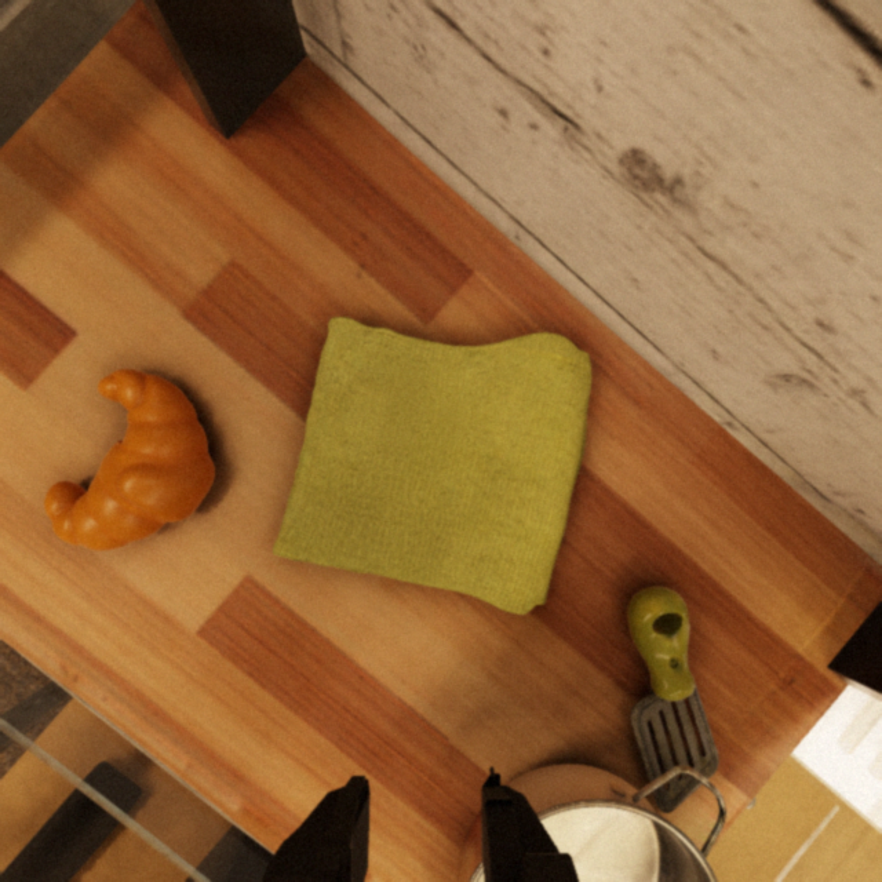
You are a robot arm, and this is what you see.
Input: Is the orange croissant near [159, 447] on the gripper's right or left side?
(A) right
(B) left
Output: B
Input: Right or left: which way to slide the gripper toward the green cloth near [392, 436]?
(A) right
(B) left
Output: B
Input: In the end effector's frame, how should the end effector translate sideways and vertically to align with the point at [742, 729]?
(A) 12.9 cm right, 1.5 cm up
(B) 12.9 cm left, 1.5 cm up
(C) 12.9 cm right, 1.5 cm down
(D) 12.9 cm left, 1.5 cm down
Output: C
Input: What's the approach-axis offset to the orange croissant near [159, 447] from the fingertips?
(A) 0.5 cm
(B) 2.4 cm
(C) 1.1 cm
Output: B
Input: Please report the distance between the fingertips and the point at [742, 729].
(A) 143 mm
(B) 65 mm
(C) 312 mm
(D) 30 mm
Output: A
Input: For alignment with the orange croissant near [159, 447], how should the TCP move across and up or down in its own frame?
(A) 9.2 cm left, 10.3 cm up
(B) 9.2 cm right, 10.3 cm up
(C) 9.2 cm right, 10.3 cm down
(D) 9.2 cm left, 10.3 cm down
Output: A
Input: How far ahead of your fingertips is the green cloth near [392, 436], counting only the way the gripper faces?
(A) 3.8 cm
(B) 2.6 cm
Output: A
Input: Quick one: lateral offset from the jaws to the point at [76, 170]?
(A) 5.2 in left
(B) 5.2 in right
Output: A
